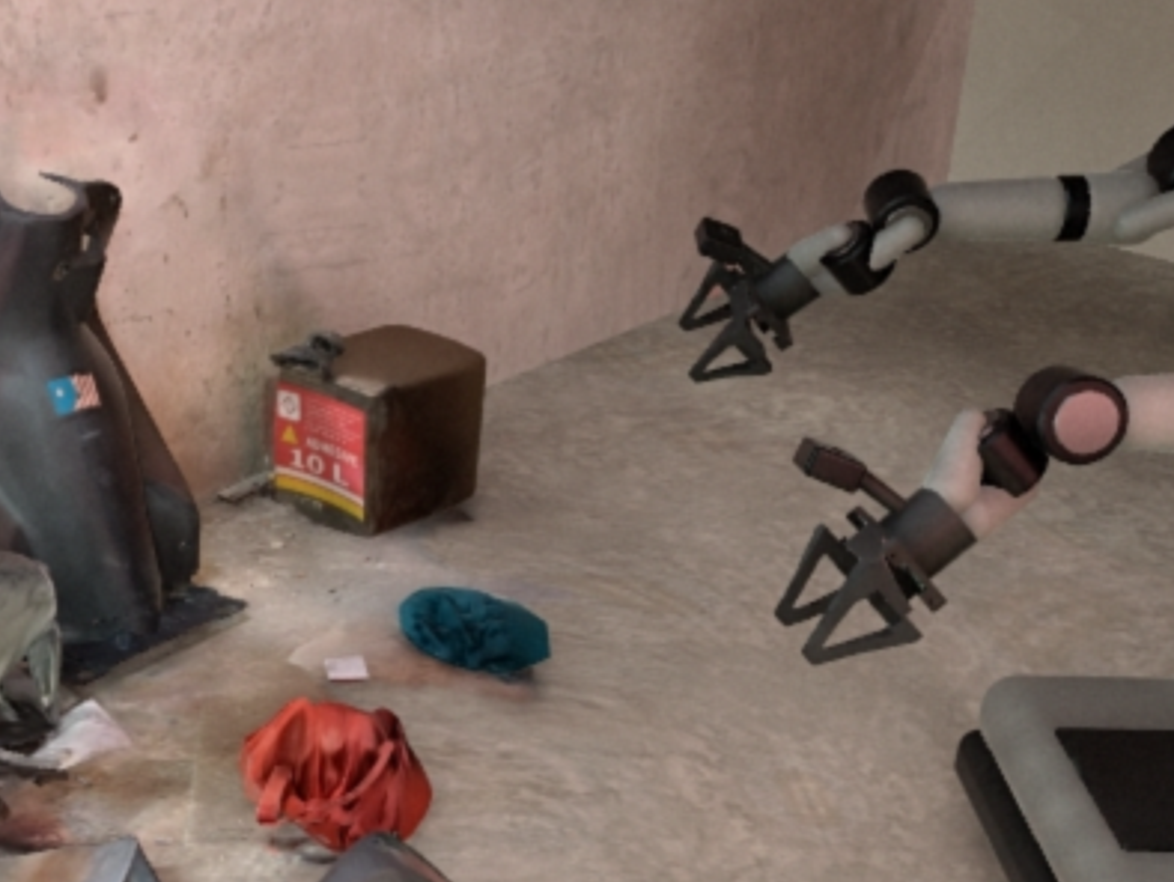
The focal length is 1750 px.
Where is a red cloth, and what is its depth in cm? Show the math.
Position in the image: (344, 800)
Edge pixels: (239, 765), (431, 787)
Size in the image = √((431 - 239)² + (787 - 765)²) = 193 px
Actual size ≈ 22.4 cm
Distance = focal length · actual size / size in the image = 1750 · 22.4 / 193 = 203.1 cm
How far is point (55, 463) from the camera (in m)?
2.193
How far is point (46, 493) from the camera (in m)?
2.196
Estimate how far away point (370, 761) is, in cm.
192.2
